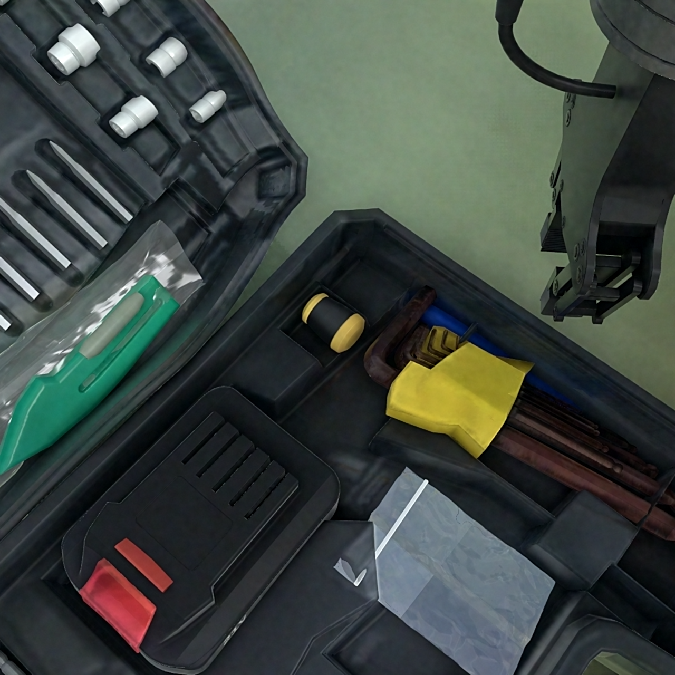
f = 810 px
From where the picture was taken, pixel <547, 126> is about 46 cm away.
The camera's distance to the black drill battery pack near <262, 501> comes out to 32 cm.
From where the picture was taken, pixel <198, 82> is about 38 cm away.
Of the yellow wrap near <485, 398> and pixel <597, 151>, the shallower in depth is pixel <597, 151>.
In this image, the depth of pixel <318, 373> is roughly 38 cm.
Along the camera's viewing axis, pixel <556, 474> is 35 cm out.
